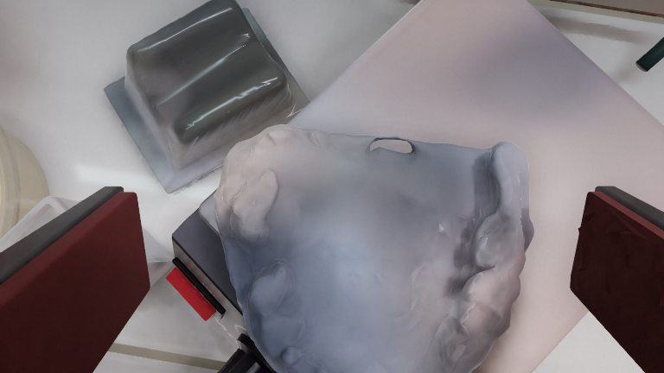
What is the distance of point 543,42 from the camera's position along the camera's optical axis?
0.126 meters

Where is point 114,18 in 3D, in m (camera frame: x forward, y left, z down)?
(0.217, 0.101, -0.078)

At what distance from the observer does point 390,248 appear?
0.109 metres

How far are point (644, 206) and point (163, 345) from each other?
0.181m

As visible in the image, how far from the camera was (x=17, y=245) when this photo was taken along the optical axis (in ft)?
0.211

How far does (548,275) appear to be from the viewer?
117 millimetres

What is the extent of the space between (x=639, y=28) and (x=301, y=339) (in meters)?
0.220

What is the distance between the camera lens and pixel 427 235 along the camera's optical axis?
0.109 meters

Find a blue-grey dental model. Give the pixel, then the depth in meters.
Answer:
(401,249), 0.110 meters

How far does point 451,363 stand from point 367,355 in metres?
0.017

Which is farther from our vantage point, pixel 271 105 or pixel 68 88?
pixel 68 88

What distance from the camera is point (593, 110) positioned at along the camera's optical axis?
0.404 ft

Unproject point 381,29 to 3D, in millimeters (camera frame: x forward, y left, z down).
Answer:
(216, -23, -73)

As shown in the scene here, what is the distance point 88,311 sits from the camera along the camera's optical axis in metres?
0.070

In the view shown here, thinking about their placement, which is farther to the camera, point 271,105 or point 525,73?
point 271,105

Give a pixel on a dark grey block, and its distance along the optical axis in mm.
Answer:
(212, 60), 187 mm

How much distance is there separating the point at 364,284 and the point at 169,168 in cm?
12.3

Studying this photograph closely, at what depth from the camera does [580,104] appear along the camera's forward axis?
0.123 m

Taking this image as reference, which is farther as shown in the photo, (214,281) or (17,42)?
(17,42)
